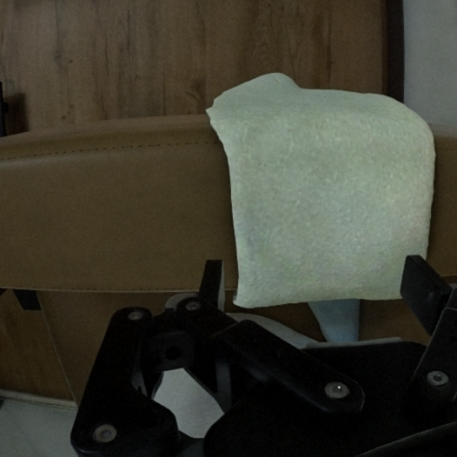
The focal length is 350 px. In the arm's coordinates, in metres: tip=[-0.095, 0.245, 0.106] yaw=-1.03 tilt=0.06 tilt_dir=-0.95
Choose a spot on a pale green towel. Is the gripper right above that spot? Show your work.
Pale green towel: at (303, 229)
Where the gripper would land: (297, 238)
Gap right in the image ≈ 0.004 m
Gap up in the image ≈ 0.005 m
Image right, in the arm's axes = (cos(yaw), sin(yaw)) = (cos(-1.03), sin(-1.03)) = (0.515, -0.857)
Image up, in the arm's axes = (-sin(yaw), cos(yaw)) = (0.857, 0.515)
Move = gap right × image right + gap up × image up = 0.004 × (0.515, -0.857) + 0.005 × (0.857, 0.515) = (0.006, -0.001) m
Goal = tip + move = (-0.095, 0.245) + (0.006, -0.001) = (-0.089, 0.244) m
Distance to move = √(0.006² + (-0.001)²) = 0.006 m
Lined up (within 0.02 m)? 0.006 < 0.02, so yes
